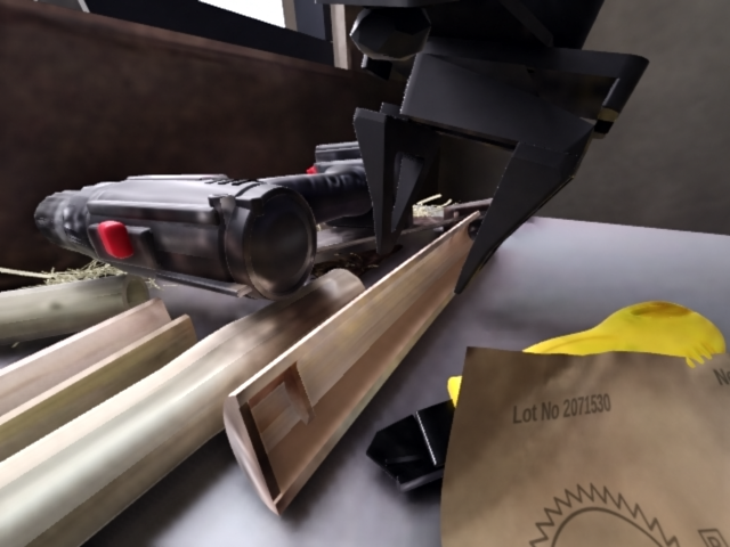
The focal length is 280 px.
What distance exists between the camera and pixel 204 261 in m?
0.112

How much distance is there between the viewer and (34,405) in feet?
0.310

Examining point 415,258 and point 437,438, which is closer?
point 437,438

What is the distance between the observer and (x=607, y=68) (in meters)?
0.083

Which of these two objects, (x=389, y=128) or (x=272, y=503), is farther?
(x=389, y=128)

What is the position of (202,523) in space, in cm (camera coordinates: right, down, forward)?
(-4.8, 7.4, 8.4)

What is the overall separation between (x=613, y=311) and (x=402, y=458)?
16.0 centimetres

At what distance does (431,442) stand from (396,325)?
6.5 centimetres

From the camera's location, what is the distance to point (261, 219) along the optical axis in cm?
11.0

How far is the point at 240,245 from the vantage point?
104mm

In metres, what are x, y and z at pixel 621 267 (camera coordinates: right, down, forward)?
(0.195, -0.005, 0.216)

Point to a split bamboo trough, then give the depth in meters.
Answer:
[292,413], 0.105 meters

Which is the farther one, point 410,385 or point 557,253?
point 557,253

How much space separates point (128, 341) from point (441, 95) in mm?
175

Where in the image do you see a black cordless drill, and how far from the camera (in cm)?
(275,237), 11.6 cm

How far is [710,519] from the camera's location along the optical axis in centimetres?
7.3

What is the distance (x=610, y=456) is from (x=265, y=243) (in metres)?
0.129

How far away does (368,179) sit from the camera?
0.148 meters

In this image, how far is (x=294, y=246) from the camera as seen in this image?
128 millimetres
